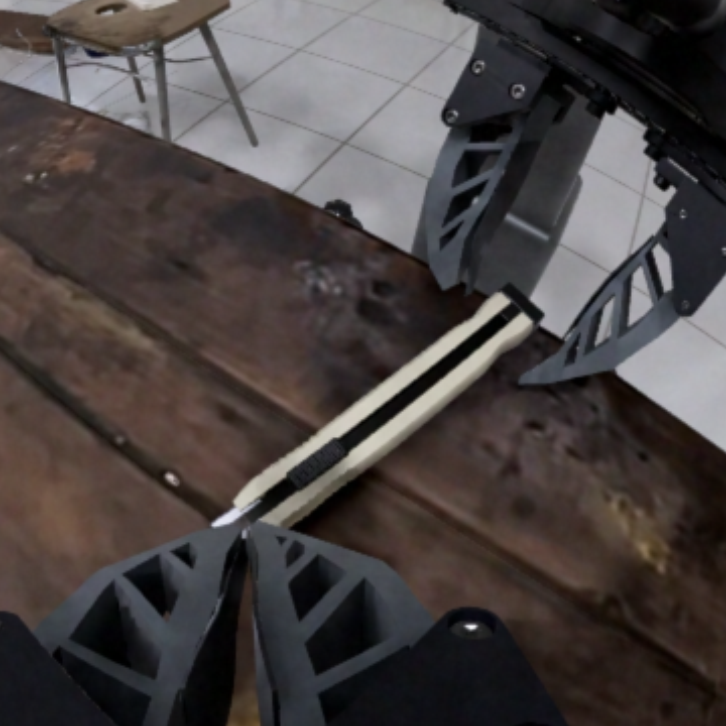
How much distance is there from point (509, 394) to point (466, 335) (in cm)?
2.7

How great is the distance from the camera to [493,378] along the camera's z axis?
0.204 metres

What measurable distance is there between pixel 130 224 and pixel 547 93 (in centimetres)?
17.4

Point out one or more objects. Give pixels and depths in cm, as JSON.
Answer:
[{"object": "cream utility knife", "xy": [503, 333], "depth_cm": 20.1}]

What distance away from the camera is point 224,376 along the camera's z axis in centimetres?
19.1

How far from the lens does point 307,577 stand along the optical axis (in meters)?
0.087

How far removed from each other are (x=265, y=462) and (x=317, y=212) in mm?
115

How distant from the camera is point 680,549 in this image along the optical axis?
0.584 ft

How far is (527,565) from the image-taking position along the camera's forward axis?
0.170 m

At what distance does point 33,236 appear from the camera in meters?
0.213

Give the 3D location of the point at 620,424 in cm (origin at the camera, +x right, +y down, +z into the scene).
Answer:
(10.0, 2.3, 20.1)

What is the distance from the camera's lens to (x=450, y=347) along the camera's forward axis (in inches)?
7.68

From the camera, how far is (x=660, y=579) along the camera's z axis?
0.563 feet

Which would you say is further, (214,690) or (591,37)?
(591,37)

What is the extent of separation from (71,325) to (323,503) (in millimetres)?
117

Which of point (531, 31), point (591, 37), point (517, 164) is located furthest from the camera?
point (517, 164)

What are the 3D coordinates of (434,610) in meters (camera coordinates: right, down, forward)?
(0.024, 0.074, 0.159)

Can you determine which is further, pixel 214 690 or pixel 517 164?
pixel 517 164
